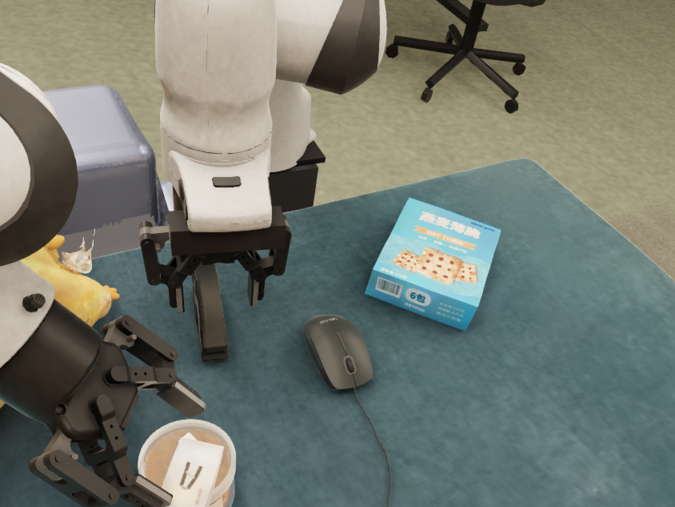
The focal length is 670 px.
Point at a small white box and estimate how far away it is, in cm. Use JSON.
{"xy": [191, 480], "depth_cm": 54.3}
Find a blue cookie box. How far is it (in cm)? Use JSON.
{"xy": [450, 270], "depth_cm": 83.6}
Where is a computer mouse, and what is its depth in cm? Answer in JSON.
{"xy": [335, 349], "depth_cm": 73.6}
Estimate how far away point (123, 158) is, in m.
0.922
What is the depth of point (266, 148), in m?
0.545
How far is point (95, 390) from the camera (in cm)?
49.0
